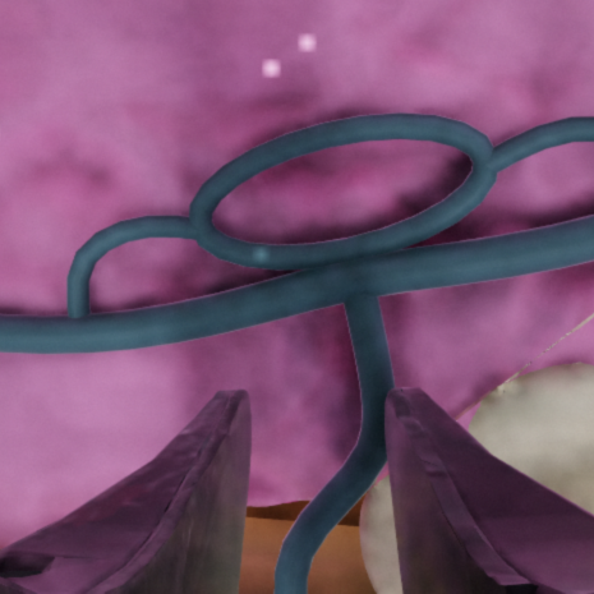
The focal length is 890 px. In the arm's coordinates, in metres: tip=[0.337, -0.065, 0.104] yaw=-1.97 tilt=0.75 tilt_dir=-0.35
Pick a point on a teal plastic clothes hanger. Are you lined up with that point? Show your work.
Teal plastic clothes hanger: at (358, 282)
Going straight down, the gripper lands at: (319, 349)
Error right in the image ~ 0.007 m
Error up in the image ~ 0.014 m
Image right, in the arm's axes = (cos(yaw), sin(yaw)) = (cos(-1.97), sin(-1.97)) = (-0.389, -0.921)
Image up, in the arm's axes = (-sin(yaw), cos(yaw)) = (0.921, -0.389)
Move = error right * image right + error up * image up = 0.007 * (-0.389, -0.921) + 0.014 * (0.921, -0.389) = (0.010, -0.012) m
New position = tip + move = (0.337, -0.065) + (0.010, -0.012) = (0.347, -0.077) m
Length of the move = sqrt(0.010**2 + (-0.012)**2) = 0.016 m
Lined up (within 0.02 m)? 0.016 < 0.02, so yes
